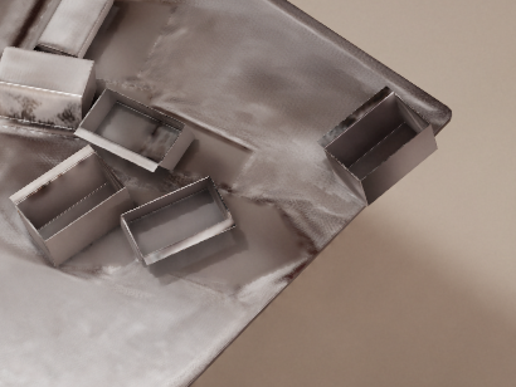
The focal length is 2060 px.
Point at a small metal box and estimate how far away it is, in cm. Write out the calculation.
Location: (58, 215)
Edges: (28, 234), (116, 175)
Span in the image = √((116 - 28)² + (234 - 175)²) = 106 px
Physical span ≈ 10.6 cm
Depth = focal length × physical span / span in the image = 2060 × 10.6 / 106 = 206.0 cm
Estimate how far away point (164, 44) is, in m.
2.20
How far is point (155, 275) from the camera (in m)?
2.06
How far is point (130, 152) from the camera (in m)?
2.09
